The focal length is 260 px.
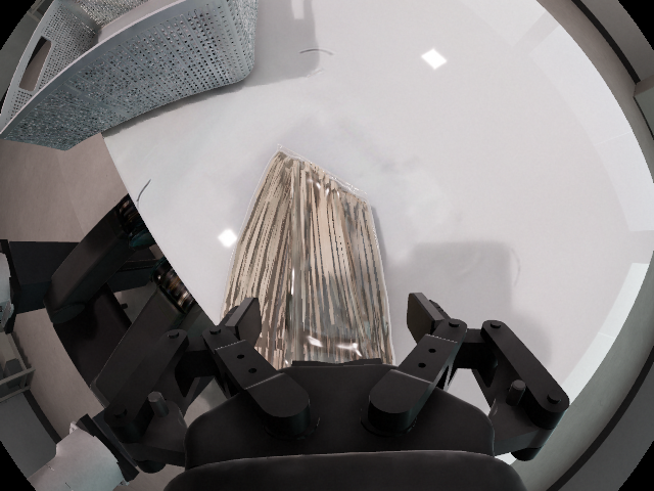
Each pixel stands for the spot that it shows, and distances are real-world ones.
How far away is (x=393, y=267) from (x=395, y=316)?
4.6cm

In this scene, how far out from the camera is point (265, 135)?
0.761ft

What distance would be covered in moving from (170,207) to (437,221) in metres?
0.265

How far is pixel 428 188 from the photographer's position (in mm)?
231

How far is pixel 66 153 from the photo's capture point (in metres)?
1.003

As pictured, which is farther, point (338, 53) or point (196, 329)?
point (196, 329)

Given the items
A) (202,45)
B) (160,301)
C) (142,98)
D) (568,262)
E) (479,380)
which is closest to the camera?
(479,380)

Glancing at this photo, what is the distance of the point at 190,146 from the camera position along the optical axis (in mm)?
233

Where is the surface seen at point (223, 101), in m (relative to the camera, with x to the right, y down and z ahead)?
(-0.109, -0.151, 0.232)

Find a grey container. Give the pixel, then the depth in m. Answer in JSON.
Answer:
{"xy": [112, 75], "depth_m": 0.146}

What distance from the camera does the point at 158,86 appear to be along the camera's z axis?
0.193m

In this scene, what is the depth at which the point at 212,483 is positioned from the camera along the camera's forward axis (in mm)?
21

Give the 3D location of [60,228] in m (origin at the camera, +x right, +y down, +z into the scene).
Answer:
(-1.621, -0.103, 1.004)

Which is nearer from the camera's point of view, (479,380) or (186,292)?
(479,380)

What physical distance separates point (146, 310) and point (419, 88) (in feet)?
1.945

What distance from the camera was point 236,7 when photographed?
0.137 m

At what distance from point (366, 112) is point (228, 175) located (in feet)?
0.482

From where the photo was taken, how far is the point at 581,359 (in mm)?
228
